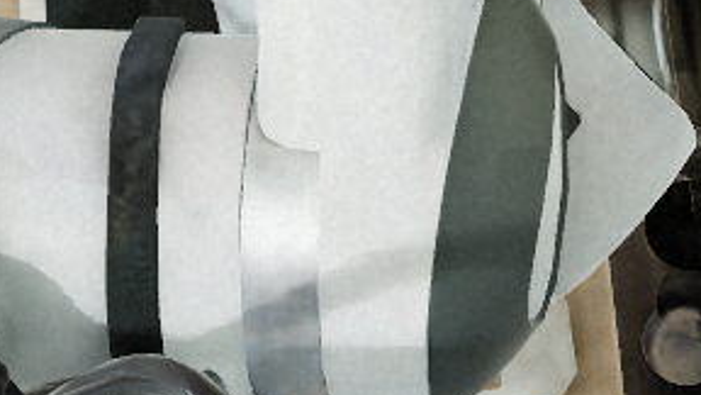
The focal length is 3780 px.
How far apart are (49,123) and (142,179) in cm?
2.9

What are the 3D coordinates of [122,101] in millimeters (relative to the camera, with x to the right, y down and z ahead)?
(-54, -23, 907)

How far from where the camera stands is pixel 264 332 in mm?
905

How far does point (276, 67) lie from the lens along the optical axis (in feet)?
2.951

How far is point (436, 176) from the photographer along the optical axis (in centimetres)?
89.6

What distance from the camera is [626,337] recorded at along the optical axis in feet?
6.759

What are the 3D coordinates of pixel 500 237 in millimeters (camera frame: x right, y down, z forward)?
(36, 10, 904)

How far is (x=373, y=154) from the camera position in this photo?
89.5cm

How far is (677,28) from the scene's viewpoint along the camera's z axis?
1.915 m

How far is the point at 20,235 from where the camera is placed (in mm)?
904

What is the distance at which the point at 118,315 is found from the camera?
90.4 centimetres

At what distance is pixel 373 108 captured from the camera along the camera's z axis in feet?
2.939

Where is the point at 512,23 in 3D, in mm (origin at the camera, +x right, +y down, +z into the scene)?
(40, -43, 924)
